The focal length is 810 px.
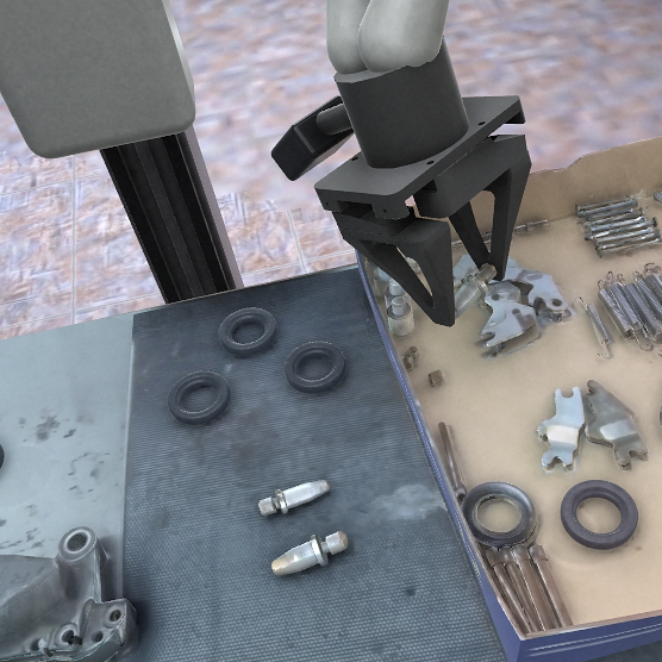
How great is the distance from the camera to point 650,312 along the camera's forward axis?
558mm

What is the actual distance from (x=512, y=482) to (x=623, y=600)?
96mm

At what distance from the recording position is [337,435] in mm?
542

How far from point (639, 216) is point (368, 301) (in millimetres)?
230

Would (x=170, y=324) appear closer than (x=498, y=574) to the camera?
No

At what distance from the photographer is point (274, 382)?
1.912ft

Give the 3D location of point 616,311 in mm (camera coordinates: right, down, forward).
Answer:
(202, -14, 564)

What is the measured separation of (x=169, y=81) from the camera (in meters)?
0.78

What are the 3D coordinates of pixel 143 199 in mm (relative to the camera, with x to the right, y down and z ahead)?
(-231, -162, 1018)

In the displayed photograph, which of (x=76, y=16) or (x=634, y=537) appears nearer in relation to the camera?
(x=634, y=537)

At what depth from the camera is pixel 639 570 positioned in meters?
0.44

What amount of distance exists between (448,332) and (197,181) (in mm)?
526

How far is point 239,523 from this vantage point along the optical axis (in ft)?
1.66

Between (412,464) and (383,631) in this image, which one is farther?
(412,464)

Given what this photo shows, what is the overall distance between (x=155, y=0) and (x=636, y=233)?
46.0cm

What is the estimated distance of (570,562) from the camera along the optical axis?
45.1cm

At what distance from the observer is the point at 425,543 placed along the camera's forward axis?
476 mm
